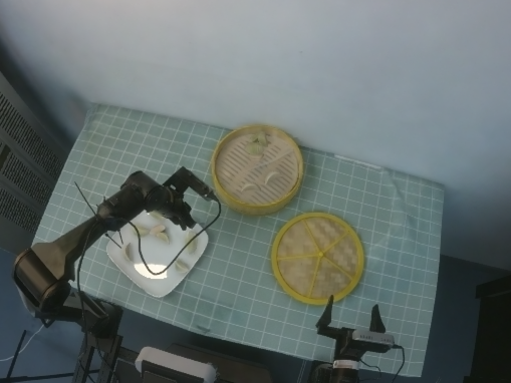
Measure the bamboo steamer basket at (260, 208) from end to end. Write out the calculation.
Physical size ~ 27.0 cm
Edge pixels: (257, 125), (257, 216)
Apparent size = 216 - 125 = 91 px
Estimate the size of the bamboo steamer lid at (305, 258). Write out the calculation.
Physical size ~ 25.9 cm
Edge pixels: (271, 258), (364, 258)
Apparent size = 364 - 271 = 93 px
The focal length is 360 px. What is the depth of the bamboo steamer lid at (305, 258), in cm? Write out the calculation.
Distance from the camera = focal length * physical size / apparent size = 360 * 25.9 / 93 = 100.3 cm
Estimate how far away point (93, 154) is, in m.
1.064
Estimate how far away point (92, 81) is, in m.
1.022
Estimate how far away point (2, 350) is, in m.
1.461
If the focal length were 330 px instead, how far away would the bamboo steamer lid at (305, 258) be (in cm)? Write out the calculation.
Distance from the camera = focal length * physical size / apparent size = 330 * 25.9 / 93 = 91.9 cm
